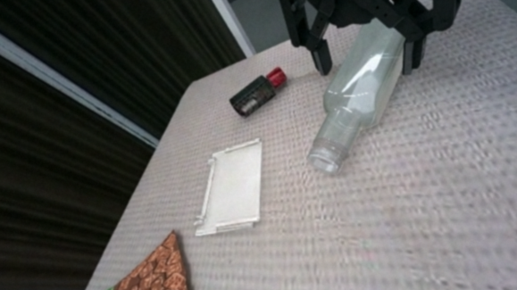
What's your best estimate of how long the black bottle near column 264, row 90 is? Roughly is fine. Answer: 3 in
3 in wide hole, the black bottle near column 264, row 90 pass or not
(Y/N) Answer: Y
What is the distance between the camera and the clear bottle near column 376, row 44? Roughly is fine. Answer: 9 in
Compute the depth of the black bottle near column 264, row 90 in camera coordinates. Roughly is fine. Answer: 13 in
